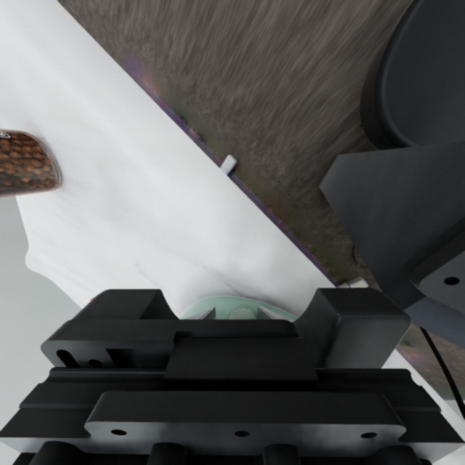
**Question:** I need to line up with the black power cord at (445, 369). How far sideways?
A: left 32 cm
B: right 32 cm
**Answer:** B

**Question:** What is the separation between the fingertips and the spot at (56, 89)?
A: 19 cm
B: 79 cm
C: 49 cm
D: 31 cm
**Answer:** D

**Question:** How far is the black power cord at (445, 369) from me, looking through this camera?
A: 8 cm
B: 23 cm
C: 5 cm
D: 14 cm
**Answer:** B

**Question:** In the wrist camera's image, what's the vertical gap between the black power cord at (445, 369) and the gripper's pointing direction?
A: up 15 cm
B: down 15 cm
**Answer:** B

**Question:** What vertical correction in the tool frame aligns the tool tip with the spot at (47, 22)?
A: up 26 cm
B: down 26 cm
**Answer:** A

**Question:** The spot at (47, 22) sits on which side of the fingers, left or right?
A: left
B: right
**Answer:** A

**Question:** From the wrist cam's point of view, where is the spot at (437, 204) relative to the gripper's aim, horizontally and vertically?
A: right 18 cm and down 10 cm
B: left 18 cm and up 10 cm
C: left 18 cm and down 10 cm
D: right 18 cm and up 10 cm
**Answer:** D

**Question:** Distance the end effector must still advance to draw level with the spot at (437, 204)?
A: 2 cm
B: 12 cm
C: 7 cm
D: 3 cm
**Answer:** D

